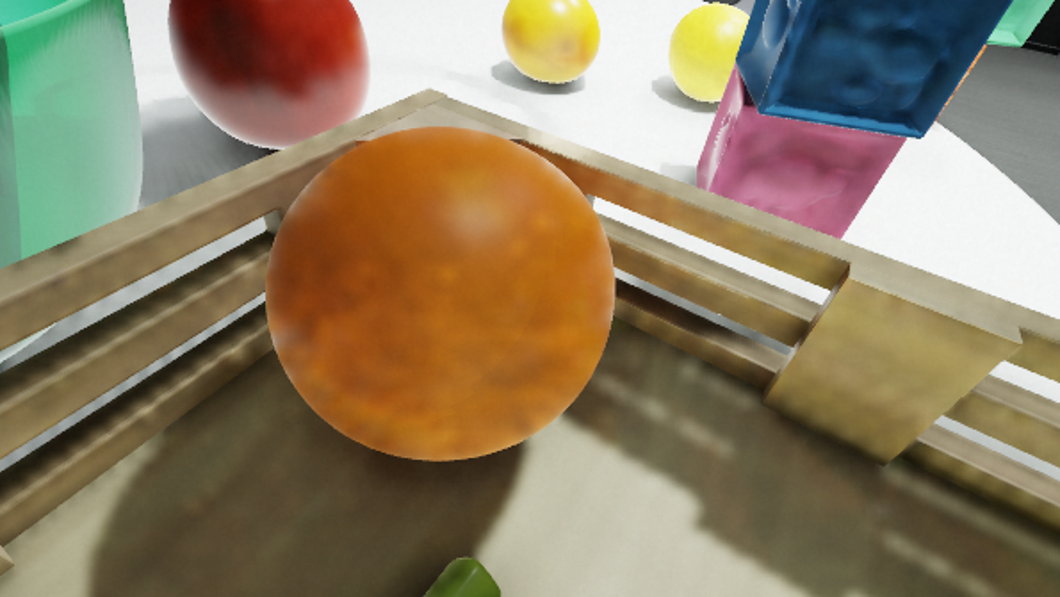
Quick one: is the orange at (399, 261) under 0.03 m wide?
no
How far off is the yellow fruit at (551, 41) from whoever took this picture in meters? Tell me briefly.
About 0.276 m.
